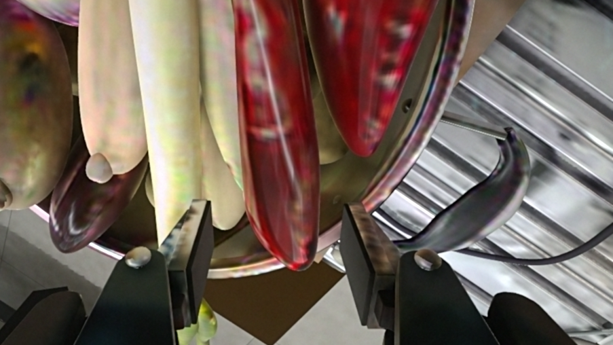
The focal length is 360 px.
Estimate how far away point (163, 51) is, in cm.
11.3
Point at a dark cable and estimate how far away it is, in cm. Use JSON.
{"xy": [577, 251], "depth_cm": 25.5}
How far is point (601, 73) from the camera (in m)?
0.225
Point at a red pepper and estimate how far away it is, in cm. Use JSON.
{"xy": [258, 17], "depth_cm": 10.9}
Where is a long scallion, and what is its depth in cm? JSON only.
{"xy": [182, 32], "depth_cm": 11.3}
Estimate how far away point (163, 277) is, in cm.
8.0
